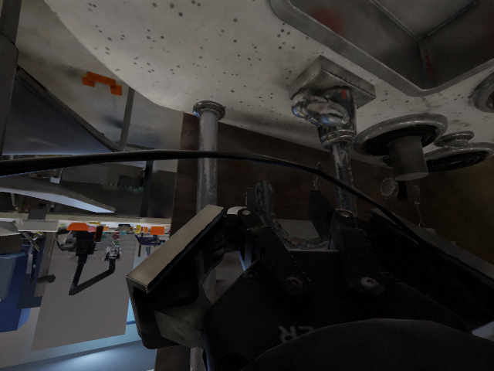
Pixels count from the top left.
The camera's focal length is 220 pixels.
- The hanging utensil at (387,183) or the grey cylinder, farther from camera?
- The hanging utensil.
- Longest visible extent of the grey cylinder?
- Approximately 2.8 in.
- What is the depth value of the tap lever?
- Approximately 7.7 in.
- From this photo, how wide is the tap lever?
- Approximately 1.0 in.
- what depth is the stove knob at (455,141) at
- Approximately 14.9 in.
